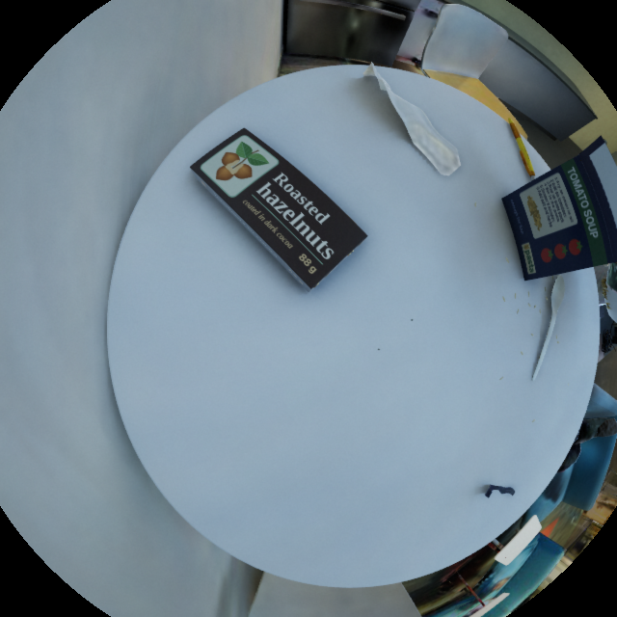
* **farther from camera (the dark printed bar package at 308,256 vs the pen at 519,140):** the pen
* **the white spoon at 557,299 distance from lens:** 9 inches
* **nearer of the spot at 491,132 and the spot at 467,406:** the spot at 467,406
* **d(the dark blue open carton at 541,220, the dark printed bar package at 308,256):** 10 inches
* **the dark blue open carton at 541,220 depth value:** 7 inches
* **measured depth of the spot at 157,283:** 8 inches
* **distance camera to the spot at 312,409:** 8 inches
